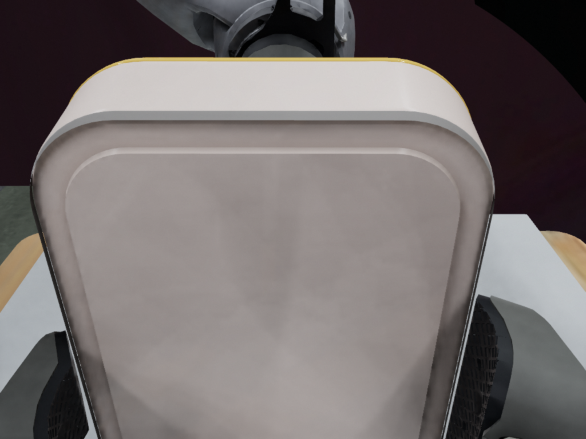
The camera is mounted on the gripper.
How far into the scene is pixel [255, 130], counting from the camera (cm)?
roughly 9.5 cm
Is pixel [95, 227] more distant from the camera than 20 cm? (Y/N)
N
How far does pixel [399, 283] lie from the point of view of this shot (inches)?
roughly 4.4 in
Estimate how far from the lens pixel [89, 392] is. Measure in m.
roughly 0.130 m
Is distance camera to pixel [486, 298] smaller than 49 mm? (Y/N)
N
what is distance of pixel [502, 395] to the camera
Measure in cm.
roughly 9.0 cm
